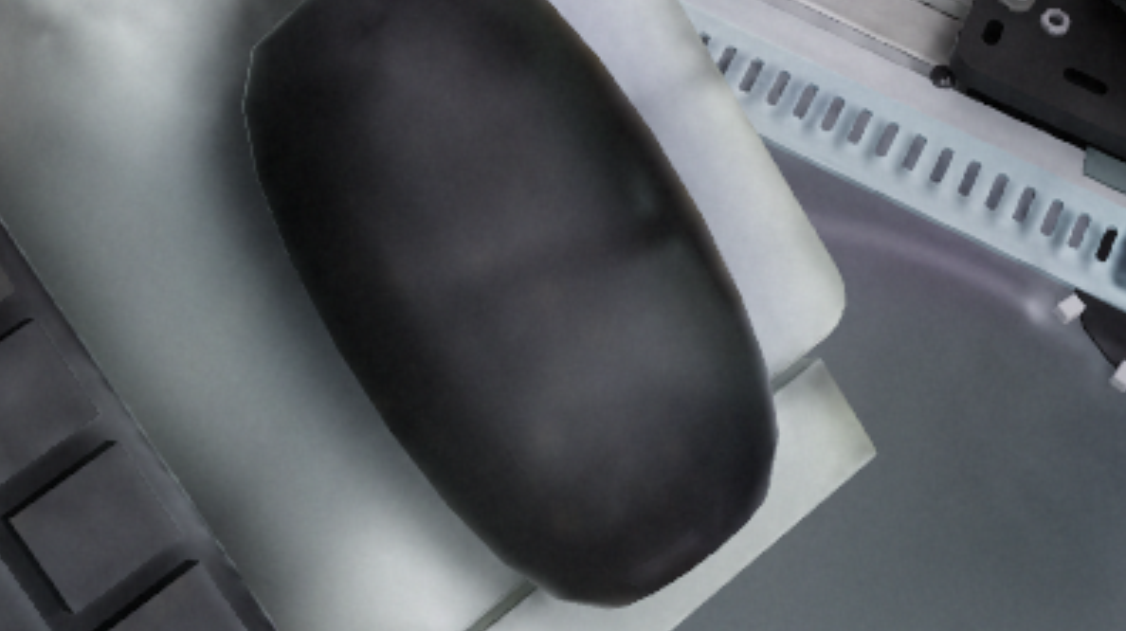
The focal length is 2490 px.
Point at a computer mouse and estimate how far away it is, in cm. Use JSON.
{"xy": [425, 231], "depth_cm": 35.0}
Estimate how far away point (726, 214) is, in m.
0.41
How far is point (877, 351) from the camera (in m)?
0.79
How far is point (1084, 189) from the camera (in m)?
0.83
